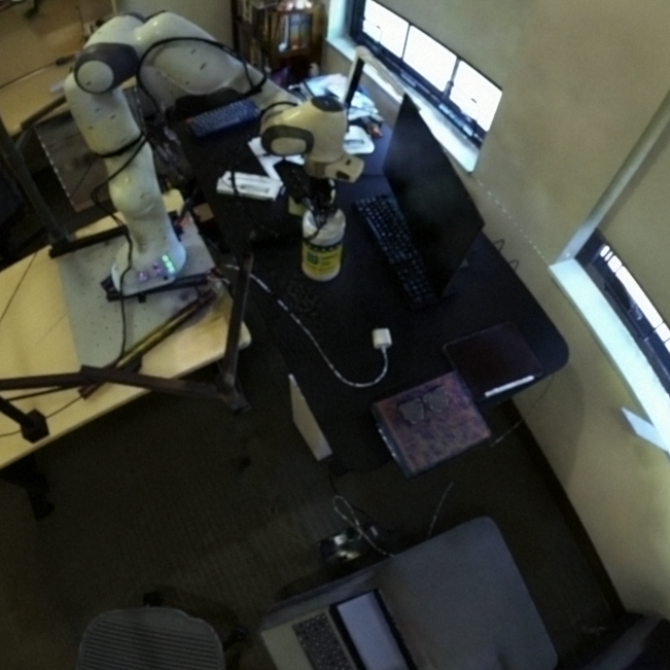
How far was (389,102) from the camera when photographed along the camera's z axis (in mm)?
1863

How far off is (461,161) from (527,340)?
0.755 meters

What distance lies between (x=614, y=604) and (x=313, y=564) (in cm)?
133.0

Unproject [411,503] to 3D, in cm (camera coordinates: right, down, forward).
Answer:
(30.4, 67.1, 168.6)

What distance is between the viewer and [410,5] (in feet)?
4.962

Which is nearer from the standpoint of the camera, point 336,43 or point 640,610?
point 640,610

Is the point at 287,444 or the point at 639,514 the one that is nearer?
the point at 639,514

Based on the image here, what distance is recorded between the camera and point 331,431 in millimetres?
1076

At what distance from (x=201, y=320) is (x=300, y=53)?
184.5cm

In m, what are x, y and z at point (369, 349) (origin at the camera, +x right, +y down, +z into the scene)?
(0.093, 0.038, 1.197)

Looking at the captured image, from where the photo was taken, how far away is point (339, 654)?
1.029 m

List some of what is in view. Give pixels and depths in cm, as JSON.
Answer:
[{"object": "black monitor", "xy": [432, 190], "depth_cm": 111.7}, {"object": "laptop", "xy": [351, 657], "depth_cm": 102.4}, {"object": "book", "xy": [458, 423], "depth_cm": 105.1}, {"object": "tablet", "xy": [483, 361], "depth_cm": 118.8}, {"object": "black swivel chair", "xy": [4, 200], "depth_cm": 162.2}, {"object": "keyboard", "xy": [224, 122], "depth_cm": 164.0}]

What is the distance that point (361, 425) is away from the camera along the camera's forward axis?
3.571 feet

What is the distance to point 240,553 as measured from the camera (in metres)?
1.550

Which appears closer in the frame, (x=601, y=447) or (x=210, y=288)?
(x=210, y=288)

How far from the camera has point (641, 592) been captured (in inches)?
49.11

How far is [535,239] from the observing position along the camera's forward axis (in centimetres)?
137.7

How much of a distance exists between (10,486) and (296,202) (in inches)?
70.68
